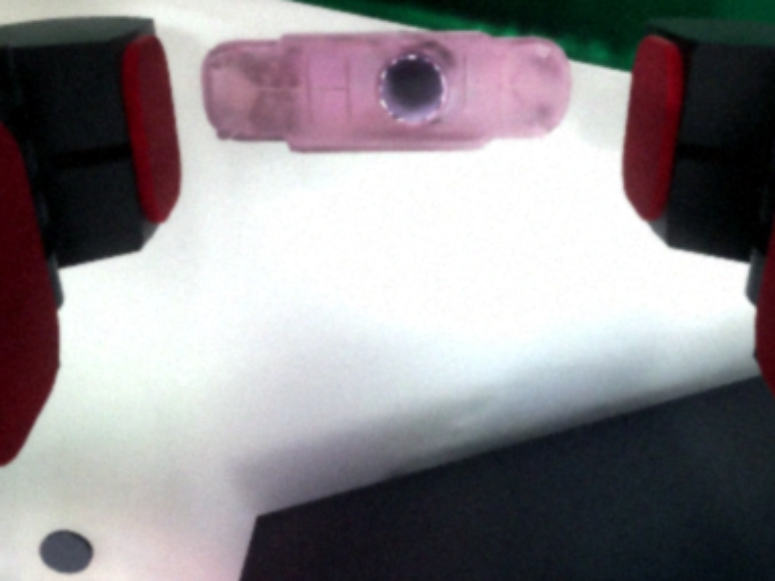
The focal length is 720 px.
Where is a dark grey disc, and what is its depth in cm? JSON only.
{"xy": [56, 545], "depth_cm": 22.8}
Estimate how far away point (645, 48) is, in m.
0.145
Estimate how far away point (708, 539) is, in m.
0.160
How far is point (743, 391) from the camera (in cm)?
20.3
